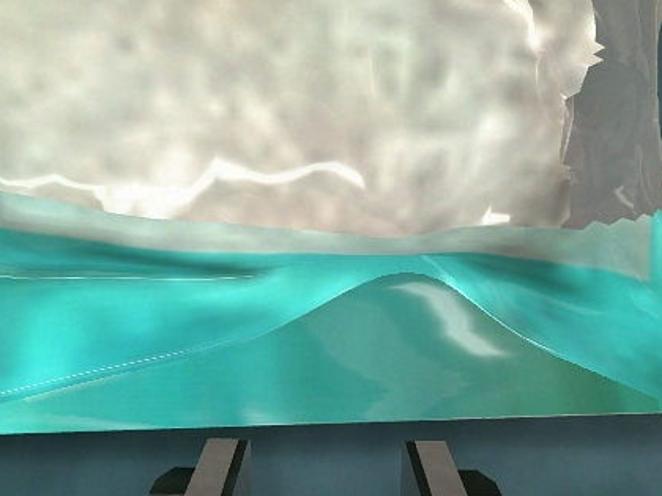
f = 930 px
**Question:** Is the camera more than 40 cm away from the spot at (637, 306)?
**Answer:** no

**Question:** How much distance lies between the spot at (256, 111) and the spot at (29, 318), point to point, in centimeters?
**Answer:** approximately 5 cm

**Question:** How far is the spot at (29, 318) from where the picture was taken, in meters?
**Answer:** approximately 0.15 m

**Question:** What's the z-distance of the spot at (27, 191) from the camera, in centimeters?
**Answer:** approximately 13 cm

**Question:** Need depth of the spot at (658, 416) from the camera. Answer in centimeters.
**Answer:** approximately 20 cm

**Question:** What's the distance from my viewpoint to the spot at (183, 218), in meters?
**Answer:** approximately 0.14 m

